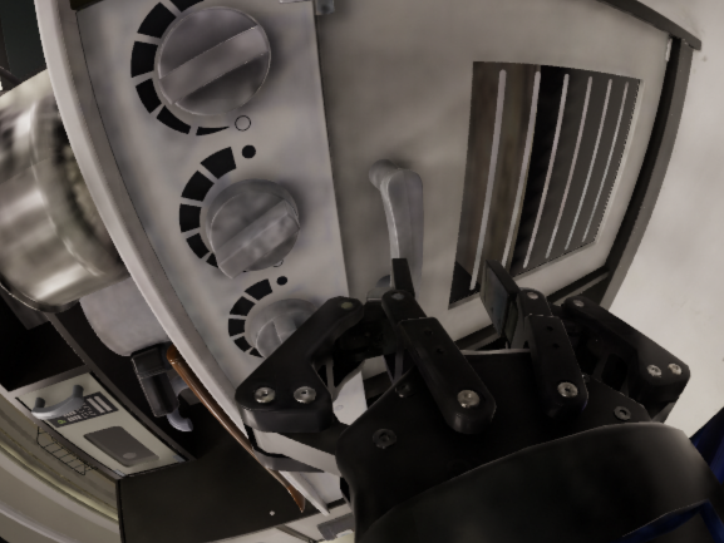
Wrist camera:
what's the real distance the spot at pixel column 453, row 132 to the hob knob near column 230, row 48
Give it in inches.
4.9in.
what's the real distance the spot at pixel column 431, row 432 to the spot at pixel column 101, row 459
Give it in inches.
25.3in.
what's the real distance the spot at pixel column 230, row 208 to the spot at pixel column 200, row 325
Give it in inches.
3.0in.
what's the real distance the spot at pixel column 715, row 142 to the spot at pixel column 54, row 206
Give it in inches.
21.0in.
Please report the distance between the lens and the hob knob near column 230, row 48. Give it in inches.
3.5in.
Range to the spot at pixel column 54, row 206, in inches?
3.4in.
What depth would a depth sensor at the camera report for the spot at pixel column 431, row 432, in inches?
2.8in.
